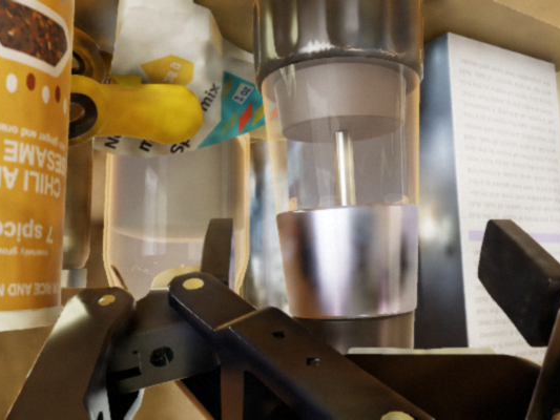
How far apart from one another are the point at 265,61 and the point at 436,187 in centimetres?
9.0

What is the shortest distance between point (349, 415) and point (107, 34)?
186 millimetres

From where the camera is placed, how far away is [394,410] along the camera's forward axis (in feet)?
0.243

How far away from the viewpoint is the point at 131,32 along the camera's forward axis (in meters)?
0.175

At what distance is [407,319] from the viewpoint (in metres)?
0.157

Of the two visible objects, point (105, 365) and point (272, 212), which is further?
point (272, 212)

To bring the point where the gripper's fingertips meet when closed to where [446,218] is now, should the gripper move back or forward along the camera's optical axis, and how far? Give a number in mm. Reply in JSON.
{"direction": "forward", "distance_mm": 31}

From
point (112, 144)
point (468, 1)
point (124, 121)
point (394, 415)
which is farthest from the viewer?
point (112, 144)

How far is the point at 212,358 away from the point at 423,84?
0.505 feet

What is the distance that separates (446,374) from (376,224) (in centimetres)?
6.5

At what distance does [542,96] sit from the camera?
0.755 feet

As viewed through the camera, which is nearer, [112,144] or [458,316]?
[458,316]

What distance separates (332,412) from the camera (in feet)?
0.242

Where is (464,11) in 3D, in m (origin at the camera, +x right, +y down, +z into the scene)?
(0.070, -0.075, 0.190)

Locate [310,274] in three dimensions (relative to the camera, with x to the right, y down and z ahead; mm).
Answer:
(9, 20, 154)

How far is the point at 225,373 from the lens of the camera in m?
0.097

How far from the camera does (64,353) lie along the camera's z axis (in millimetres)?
90

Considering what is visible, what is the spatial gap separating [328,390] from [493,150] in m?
0.163

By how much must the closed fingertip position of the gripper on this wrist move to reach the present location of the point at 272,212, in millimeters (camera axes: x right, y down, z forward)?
(-30, -6, 184)

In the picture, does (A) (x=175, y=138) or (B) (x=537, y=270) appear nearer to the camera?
(B) (x=537, y=270)

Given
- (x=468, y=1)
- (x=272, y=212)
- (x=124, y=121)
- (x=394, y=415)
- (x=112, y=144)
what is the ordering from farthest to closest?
(x=272, y=212) > (x=112, y=144) > (x=124, y=121) > (x=468, y=1) > (x=394, y=415)

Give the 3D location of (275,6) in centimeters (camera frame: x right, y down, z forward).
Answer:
(-0.1, -6.6, 16.2)

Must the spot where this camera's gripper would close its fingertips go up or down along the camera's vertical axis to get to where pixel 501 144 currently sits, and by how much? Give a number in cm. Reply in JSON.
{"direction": "up", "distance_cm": 3.5}

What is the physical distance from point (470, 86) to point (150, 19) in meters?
0.128

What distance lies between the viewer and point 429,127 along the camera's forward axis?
212mm

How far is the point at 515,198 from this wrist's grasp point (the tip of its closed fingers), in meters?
0.086

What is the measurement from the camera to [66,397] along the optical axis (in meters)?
0.080
